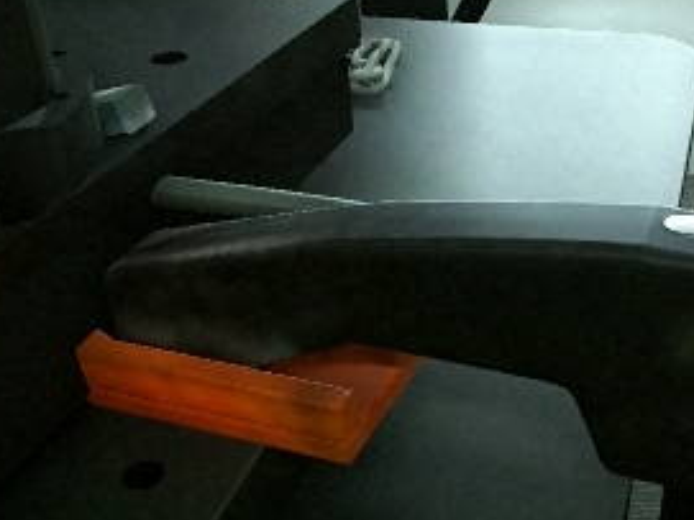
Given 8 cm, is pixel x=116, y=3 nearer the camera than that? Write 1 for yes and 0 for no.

0

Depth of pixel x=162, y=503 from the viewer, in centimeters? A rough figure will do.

roughly 12 cm

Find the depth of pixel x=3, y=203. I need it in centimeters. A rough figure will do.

roughly 12 cm

